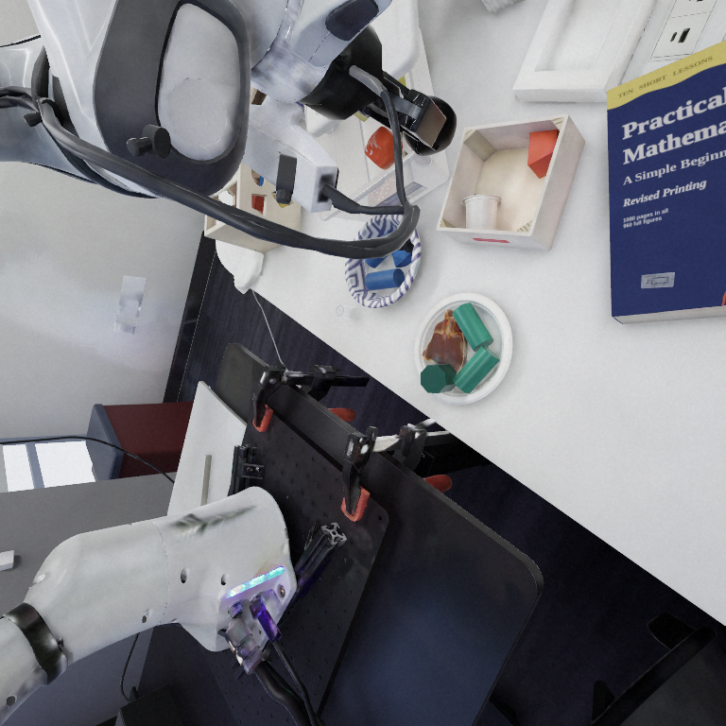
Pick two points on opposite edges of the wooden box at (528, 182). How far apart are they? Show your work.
True size ≈ 14.6 cm
Edges: (454, 162), (569, 193)
Size in the image = √((569 - 454)² + (193 - 162)²) = 119 px
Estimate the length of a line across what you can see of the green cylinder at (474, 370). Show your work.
True size ≈ 6.3 cm
Edges: (459, 388), (492, 351)
Size in the image = √((492 - 459)² + (388 - 351)²) = 50 px
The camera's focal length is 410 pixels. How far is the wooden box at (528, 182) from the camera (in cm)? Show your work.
Distance = focal length · true size / size in the image = 410 · 14.6 / 119 = 50.3 cm
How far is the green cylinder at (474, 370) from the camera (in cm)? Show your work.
Distance = focal length · true size / size in the image = 410 · 6.3 / 50 = 51.7 cm
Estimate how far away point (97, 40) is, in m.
0.194
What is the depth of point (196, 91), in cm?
21.5
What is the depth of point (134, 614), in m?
0.395
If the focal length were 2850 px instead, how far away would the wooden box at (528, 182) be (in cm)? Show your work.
Distance = focal length · true size / size in the image = 2850 · 14.6 / 119 = 349.7 cm
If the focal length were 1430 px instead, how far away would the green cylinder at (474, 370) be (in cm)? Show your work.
Distance = focal length · true size / size in the image = 1430 · 6.3 / 50 = 180.2 cm
